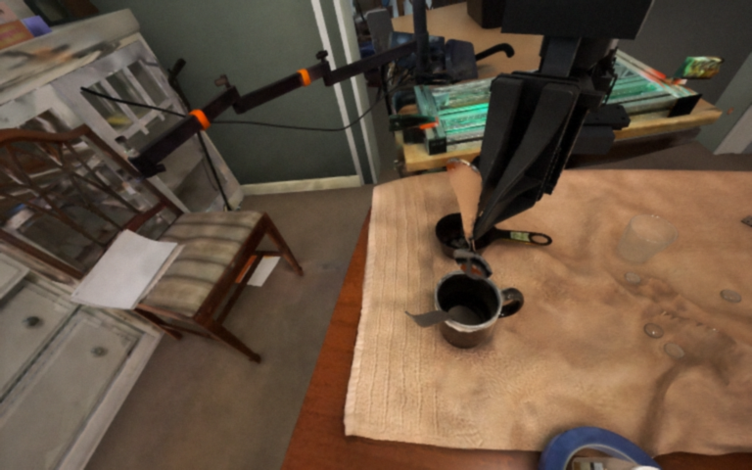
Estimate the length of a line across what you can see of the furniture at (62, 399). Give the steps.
True size ≈ 27.3 cm
Edge pixels: (24, 375), (87, 416)
Apparent size = √((87 - 24)² + (416 - 375)²) = 75 px
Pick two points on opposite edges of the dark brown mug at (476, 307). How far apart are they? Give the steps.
True size ≈ 7.8 cm
Edge pixels: (447, 274), (493, 327)
Apparent size = √((493 - 447)² + (327 - 274)²) = 70 px
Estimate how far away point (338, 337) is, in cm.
41.9
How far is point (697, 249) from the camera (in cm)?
41.1
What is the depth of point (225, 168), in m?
1.868
